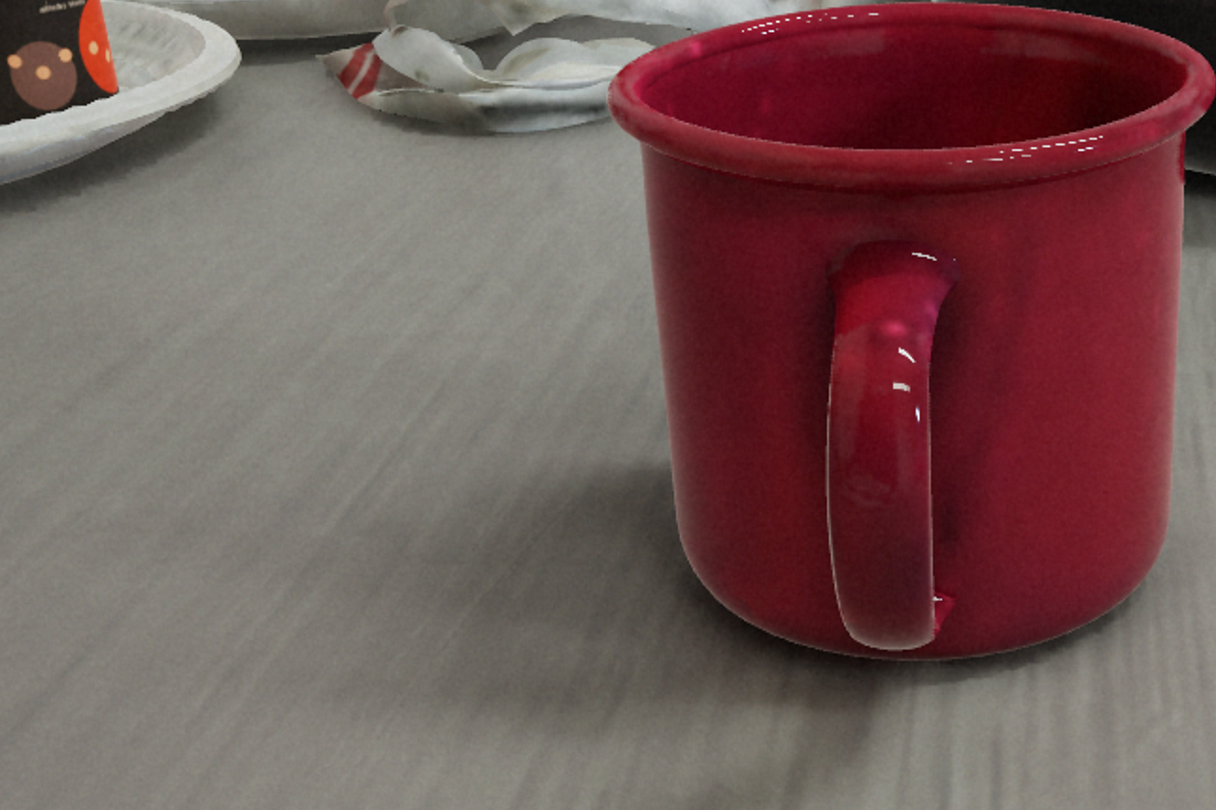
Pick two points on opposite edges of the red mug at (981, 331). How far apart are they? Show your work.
Actual size ≈ 7.7 cm
Opposite edges: (657, 331), (1177, 331)
Apparent size = 1177 - 657 = 520 px
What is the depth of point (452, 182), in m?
0.527
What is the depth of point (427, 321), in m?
0.427
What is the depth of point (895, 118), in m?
0.325
